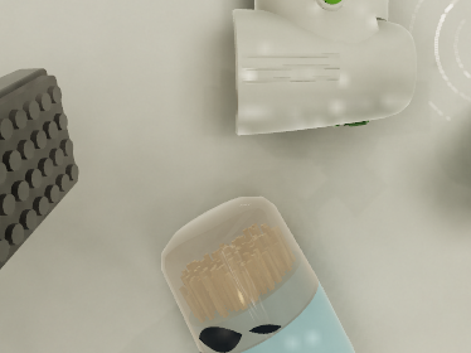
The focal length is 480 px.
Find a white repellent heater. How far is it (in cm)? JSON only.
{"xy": [341, 57], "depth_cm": 12.9}
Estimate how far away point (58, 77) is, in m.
0.177
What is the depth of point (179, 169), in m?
0.180
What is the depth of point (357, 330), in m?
0.185
